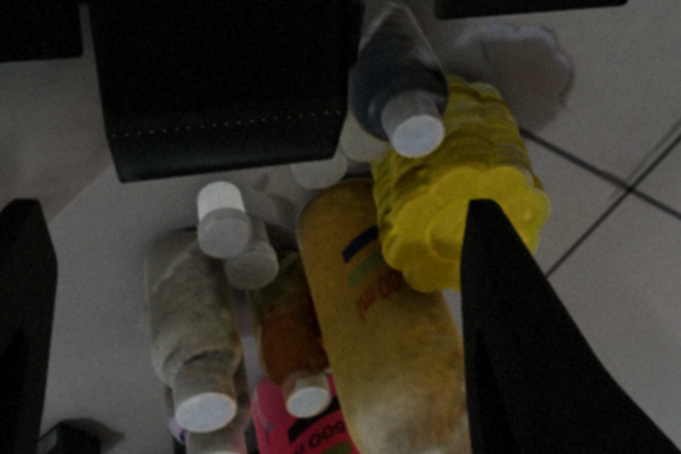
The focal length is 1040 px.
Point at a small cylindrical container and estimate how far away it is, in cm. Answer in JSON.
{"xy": [230, 237], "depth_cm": 55.9}
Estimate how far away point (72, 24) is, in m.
0.128
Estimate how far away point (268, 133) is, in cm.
14.2
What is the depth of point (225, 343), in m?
0.538
